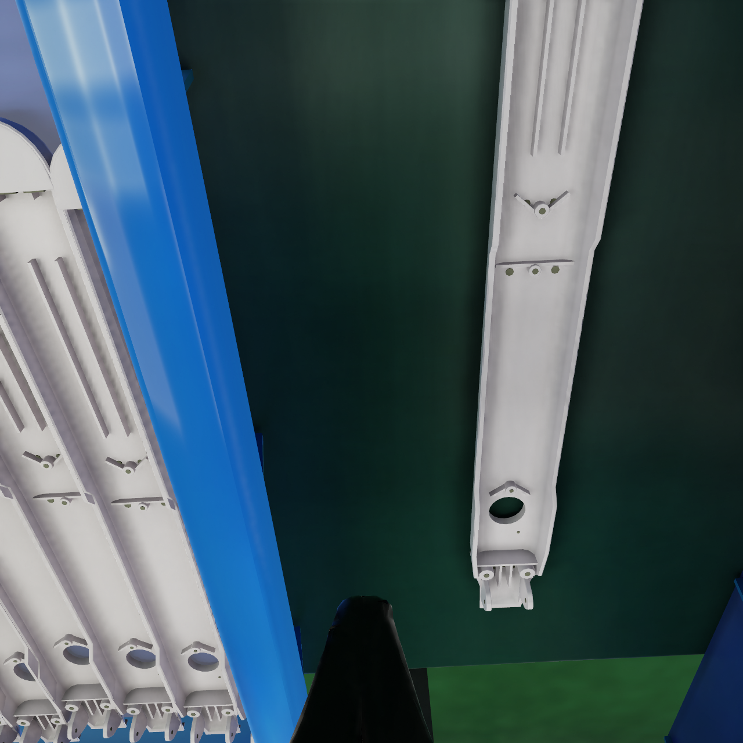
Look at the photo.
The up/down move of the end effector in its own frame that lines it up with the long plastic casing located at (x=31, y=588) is 10.0 centimeters down.
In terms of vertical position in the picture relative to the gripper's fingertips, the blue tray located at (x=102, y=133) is further up.
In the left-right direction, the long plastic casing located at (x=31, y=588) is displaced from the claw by 13.2 centimeters to the left.
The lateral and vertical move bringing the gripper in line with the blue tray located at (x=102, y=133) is 3.3 centimeters to the left and 7.6 centimeters up.
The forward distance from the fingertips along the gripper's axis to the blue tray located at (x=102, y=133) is 1.6 centimeters.
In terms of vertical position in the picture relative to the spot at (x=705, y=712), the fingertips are further up.
